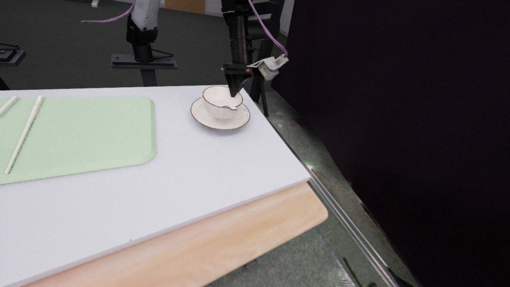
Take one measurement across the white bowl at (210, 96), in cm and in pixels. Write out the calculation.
Real size ≈ 11.4 cm
Edges: (202, 92), (239, 110)
Size in pixels = √((239 - 202)² + (110 - 92)²) = 41 px
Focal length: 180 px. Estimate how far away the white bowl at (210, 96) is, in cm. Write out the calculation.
Depth = focal length × real size / size in pixels = 180 × 11.4 / 41 = 50.0 cm
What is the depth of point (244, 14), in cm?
41.4
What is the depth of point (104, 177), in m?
0.355
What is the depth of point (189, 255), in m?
0.310
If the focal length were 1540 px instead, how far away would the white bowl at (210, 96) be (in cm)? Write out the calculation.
Depth = focal length × real size / size in pixels = 1540 × 11.4 / 41 = 428.2 cm
